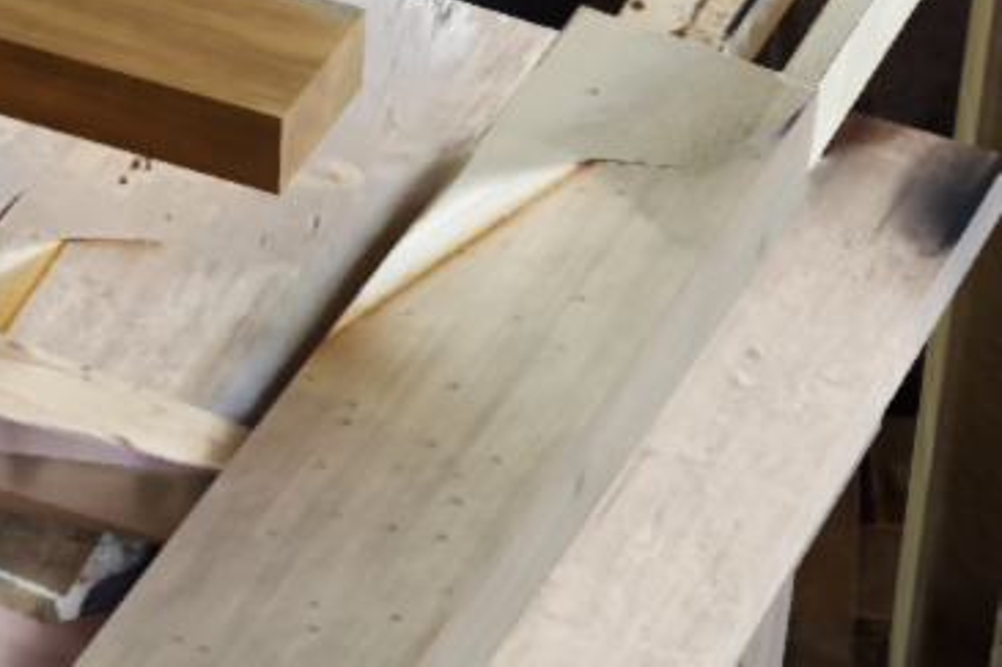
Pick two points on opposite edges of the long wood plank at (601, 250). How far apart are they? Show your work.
Real size ≈ 12.6 cm
Edges: (469, 149), (713, 336)
Apparent size = √((713 − 469)² + (336 − 149)²) = 307 px
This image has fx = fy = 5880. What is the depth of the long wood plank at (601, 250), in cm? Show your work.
Distance from the camera = focal length × real size ÷ apparent size = 5880 × 12.6 ÷ 307 = 241.3 cm
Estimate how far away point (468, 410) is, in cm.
228.8
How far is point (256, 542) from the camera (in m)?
2.221
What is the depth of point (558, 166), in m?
2.415
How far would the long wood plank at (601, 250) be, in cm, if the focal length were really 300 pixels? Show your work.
Distance from the camera = focal length × real size ÷ apparent size = 300 × 12.6 ÷ 307 = 12.3 cm
